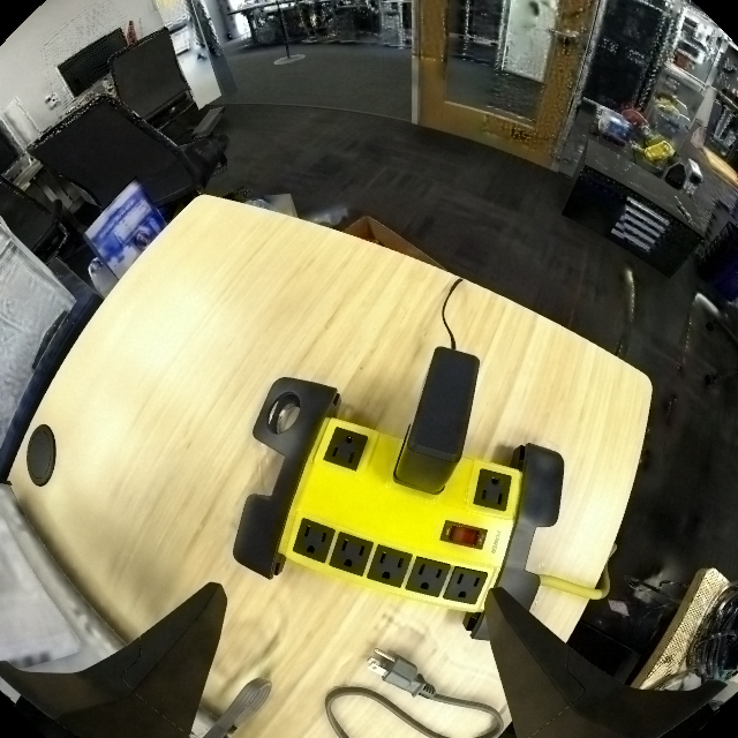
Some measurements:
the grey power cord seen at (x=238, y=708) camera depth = 14.2 centimeters
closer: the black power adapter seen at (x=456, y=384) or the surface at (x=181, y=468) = The black power adapter seen at (x=456, y=384)
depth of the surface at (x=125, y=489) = 27.7 centimeters
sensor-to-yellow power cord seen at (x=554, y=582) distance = 20.5 centimeters
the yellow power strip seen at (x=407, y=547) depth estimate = 21.2 centimeters
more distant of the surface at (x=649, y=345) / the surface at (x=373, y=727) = The surface at (x=649, y=345)
